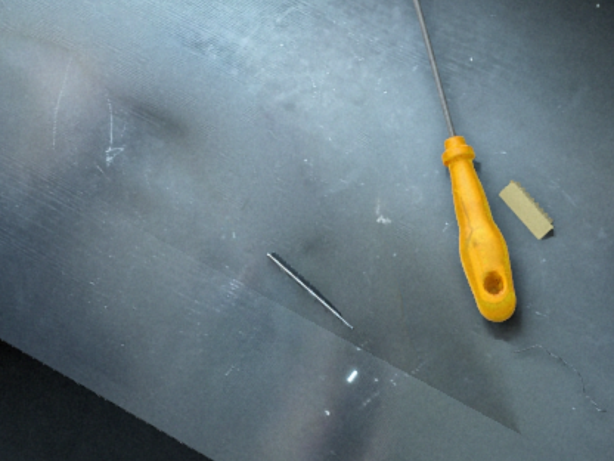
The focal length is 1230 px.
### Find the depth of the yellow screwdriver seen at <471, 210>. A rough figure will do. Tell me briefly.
Depth: 65 centimetres.

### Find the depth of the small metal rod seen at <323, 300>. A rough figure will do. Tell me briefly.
Depth: 67 centimetres.

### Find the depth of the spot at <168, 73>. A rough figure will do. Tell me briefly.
Depth: 72 centimetres.

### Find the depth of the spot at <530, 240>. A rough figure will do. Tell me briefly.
Depth: 66 centimetres.

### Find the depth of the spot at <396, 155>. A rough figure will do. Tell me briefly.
Depth: 69 centimetres.

